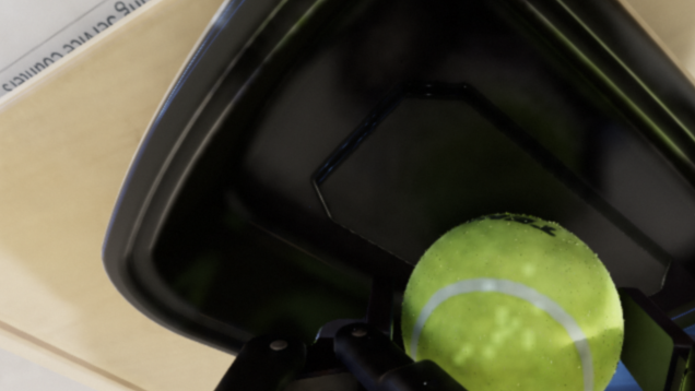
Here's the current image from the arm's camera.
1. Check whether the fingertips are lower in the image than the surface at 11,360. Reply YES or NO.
NO
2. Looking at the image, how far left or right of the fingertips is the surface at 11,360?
12.1 in left
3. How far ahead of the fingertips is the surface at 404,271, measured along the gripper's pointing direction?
0.8 in
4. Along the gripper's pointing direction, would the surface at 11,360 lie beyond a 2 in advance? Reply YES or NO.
YES
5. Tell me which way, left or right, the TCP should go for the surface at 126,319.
Left
